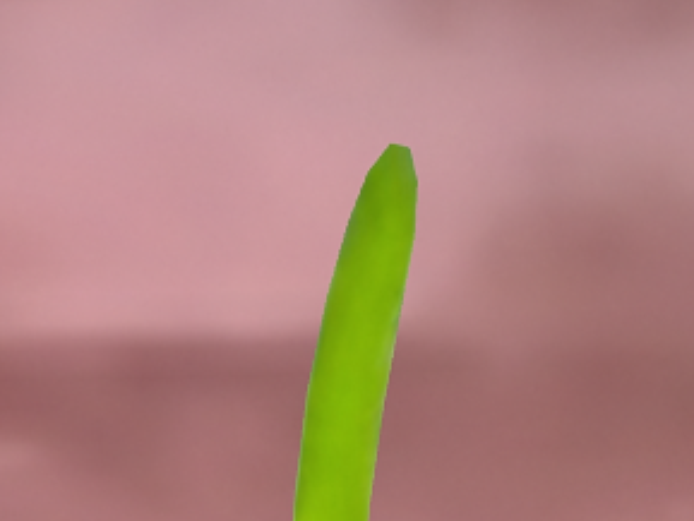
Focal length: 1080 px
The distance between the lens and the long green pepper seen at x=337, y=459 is 16.0 centimetres.
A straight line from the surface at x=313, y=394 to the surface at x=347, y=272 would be 1.9 centimetres long.
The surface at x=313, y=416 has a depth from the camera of 16.0 centimetres.
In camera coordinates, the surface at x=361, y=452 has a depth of 16.1 centimetres.
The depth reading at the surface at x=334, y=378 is 15.7 centimetres.
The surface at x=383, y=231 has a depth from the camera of 15.3 centimetres.
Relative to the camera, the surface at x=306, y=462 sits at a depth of 16.2 centimetres.
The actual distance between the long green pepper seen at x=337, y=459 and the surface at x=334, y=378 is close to 1.3 centimetres.
